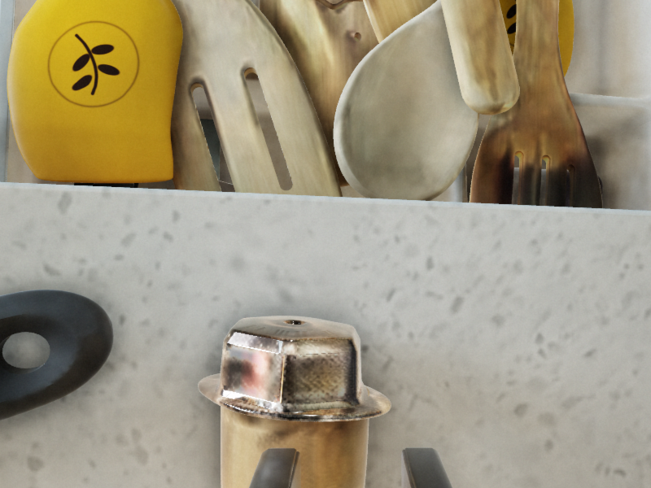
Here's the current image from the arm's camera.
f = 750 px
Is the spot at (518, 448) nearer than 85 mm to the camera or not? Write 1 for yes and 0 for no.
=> 0
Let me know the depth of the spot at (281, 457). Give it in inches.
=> 5.5 in.
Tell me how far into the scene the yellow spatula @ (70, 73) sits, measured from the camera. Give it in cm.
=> 28.4 cm.
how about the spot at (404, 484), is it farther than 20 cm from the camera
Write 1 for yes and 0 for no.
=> 0
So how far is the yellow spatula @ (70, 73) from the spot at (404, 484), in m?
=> 0.211 m.
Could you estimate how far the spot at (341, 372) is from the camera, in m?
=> 0.162 m.
